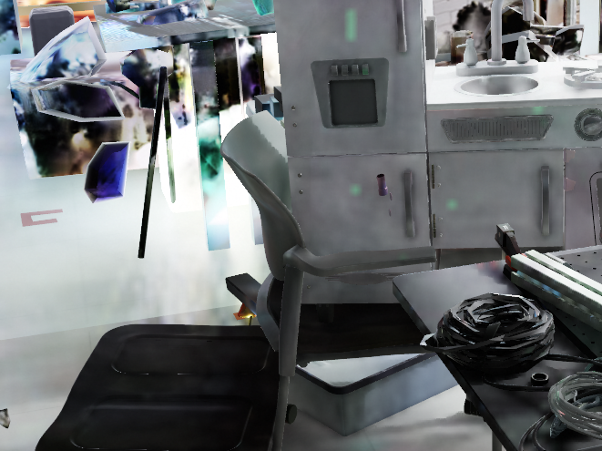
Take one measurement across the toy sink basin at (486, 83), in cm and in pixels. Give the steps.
Actual size ≈ 16.4 cm
Edges: (454, 85), (544, 85)
Size in pixels = 544 - 454 = 90 px
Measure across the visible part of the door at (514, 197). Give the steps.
Actual size ≈ 23.7 cm
Edges: (430, 199), (563, 197)
Size in pixels = sqrt((563 - 430)^2 + (199 - 197)^2) = 133 px
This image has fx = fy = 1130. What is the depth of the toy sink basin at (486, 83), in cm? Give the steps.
Distance = focal length * actual size / size in pixels = 1130 * 16.4 / 90 = 205.9 cm
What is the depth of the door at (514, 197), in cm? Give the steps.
Distance = focal length * actual size / size in pixels = 1130 * 23.7 / 133 = 201.4 cm
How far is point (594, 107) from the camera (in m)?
1.95
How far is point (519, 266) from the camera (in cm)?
152.6
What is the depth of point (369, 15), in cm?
193.5
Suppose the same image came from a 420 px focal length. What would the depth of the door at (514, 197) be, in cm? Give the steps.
Distance = focal length * actual size / size in pixels = 420 * 23.7 / 133 = 74.8 cm
